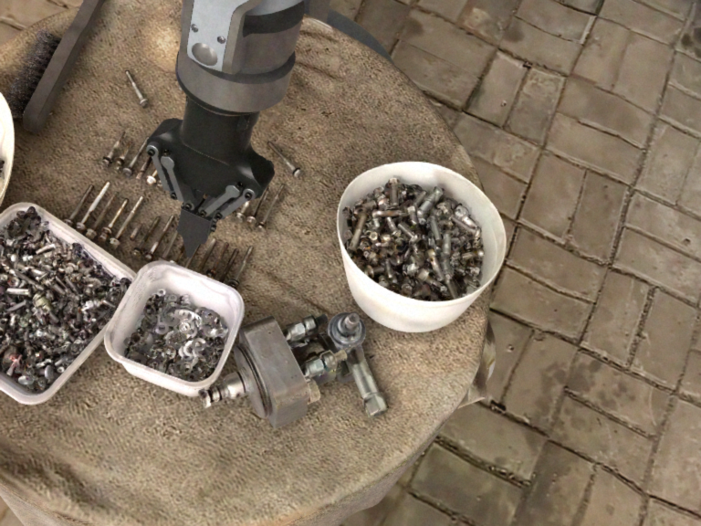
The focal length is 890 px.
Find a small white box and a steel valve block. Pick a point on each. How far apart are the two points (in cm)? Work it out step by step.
Small white box: at (214, 296), depth: about 79.6 cm
Steel valve block: at (288, 374), depth: about 75.2 cm
Gap in the image plane: about 9.4 cm
Depth gap = 79.6 - 75.2 = 4.4 cm
Straight-line distance = sqrt(gap in the image plane^2 + depth gap^2) = sqrt(9.4^2 + 4.4^2) = 10.4 cm
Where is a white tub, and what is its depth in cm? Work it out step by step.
Position in the image: (375, 303)
Opposite edges: (406, 161), (441, 327)
Size in the image = sqrt((441 - 406)^2 + (327 - 161)^2) = 170 px
Actual size: about 15.8 cm
Depth = focal length * actual size / size in the image = 890 * 15.8 / 170 = 82.7 cm
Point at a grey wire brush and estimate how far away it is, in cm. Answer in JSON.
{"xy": [56, 63], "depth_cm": 88.7}
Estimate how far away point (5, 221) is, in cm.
80.2
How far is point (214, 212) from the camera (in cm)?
67.8
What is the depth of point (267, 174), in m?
0.652
